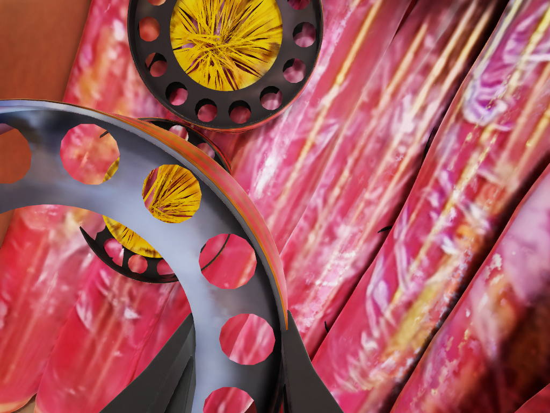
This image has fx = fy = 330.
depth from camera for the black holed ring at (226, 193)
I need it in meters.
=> 0.10 m
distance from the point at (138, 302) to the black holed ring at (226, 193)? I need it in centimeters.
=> 29 cm
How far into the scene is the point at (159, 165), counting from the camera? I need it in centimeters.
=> 11 cm
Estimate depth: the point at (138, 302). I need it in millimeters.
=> 348 mm
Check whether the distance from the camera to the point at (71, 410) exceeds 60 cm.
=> No
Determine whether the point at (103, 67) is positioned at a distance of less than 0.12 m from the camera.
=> No
